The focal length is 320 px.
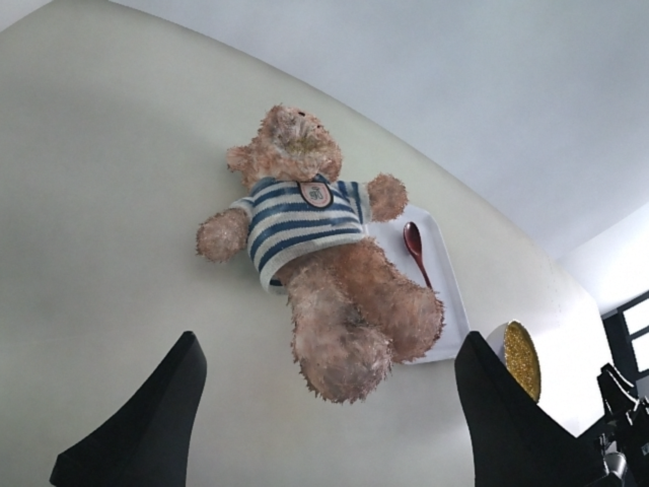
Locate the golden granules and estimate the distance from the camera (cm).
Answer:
(528, 366), 42.2 cm

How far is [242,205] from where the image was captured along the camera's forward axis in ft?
0.84

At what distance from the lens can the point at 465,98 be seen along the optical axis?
0.57 m

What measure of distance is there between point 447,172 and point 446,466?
653mm

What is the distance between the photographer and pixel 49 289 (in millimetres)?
182

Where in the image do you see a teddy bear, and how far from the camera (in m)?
[338, 339], 0.174 m

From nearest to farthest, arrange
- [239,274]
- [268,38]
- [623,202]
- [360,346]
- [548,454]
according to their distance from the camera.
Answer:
[548,454], [360,346], [239,274], [268,38], [623,202]

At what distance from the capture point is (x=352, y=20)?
0.45 m

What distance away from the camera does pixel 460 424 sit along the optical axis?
0.36m

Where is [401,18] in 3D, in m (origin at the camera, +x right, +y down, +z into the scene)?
(0.133, -0.390, 0.444)

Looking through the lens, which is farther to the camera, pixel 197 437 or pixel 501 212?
pixel 501 212

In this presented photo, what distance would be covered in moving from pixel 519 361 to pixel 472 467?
0.592ft

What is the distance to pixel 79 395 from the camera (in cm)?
16.4

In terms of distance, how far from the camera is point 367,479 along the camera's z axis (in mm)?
254

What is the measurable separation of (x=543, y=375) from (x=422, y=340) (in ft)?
2.06

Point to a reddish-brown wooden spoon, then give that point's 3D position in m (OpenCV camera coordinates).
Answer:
(415, 249), at (0.138, 0.008, 0.469)

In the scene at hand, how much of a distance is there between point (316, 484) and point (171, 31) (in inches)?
26.03

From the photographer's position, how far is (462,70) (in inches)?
20.41

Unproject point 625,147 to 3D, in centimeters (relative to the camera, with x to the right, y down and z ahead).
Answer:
(88.5, -28.2, 60.4)

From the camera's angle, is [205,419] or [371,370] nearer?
[371,370]
